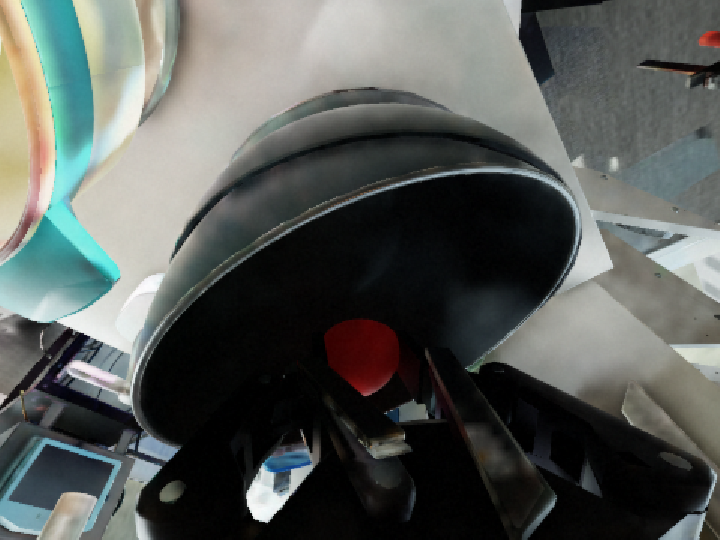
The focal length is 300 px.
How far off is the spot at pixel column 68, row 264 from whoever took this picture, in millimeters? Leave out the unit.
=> 66
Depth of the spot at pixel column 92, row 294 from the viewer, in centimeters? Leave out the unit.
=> 7.2
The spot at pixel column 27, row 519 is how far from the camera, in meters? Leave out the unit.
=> 0.759
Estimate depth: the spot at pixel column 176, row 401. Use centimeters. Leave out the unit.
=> 10.9
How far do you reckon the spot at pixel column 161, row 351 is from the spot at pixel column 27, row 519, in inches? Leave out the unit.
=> 53.8
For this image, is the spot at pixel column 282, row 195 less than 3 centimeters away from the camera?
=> No.
